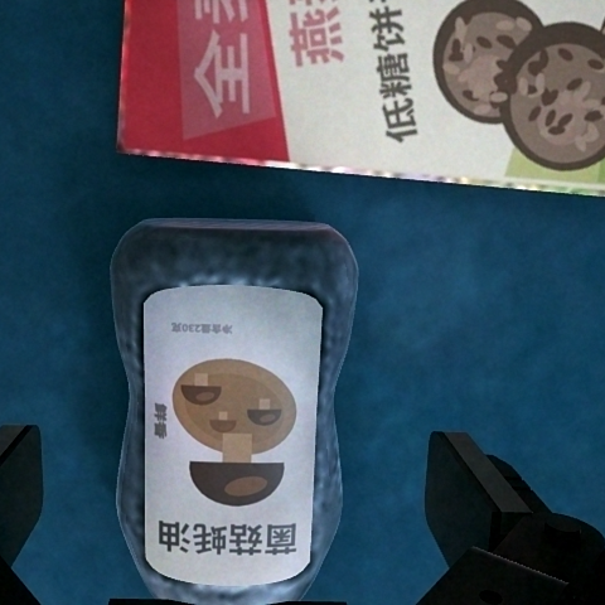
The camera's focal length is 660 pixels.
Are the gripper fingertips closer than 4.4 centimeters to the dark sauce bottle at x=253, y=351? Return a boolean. True
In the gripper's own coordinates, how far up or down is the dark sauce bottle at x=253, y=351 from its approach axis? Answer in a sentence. The TCP, moving up or down in the tool frame to center on the dark sauce bottle at x=253, y=351, needs to go 1.8 centimeters up.
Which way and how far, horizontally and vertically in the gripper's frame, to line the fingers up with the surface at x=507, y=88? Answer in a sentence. The in-plane displacement from the gripper axis to the surface at x=507, y=88 amounts to 6.8 centimeters right and 8.4 centimeters up.
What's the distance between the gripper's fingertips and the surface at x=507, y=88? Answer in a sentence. The Euclidean distance from the gripper fingertips to the surface at x=507, y=88 is 11.2 centimeters.
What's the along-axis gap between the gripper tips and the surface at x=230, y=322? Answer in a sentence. Along where the gripper points, the separation between its tips and the surface at x=230, y=322 is 2.6 centimeters.
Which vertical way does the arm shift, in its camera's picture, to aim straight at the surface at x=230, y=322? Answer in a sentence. In the gripper's camera frame, the direction toward the surface at x=230, y=322 is up.
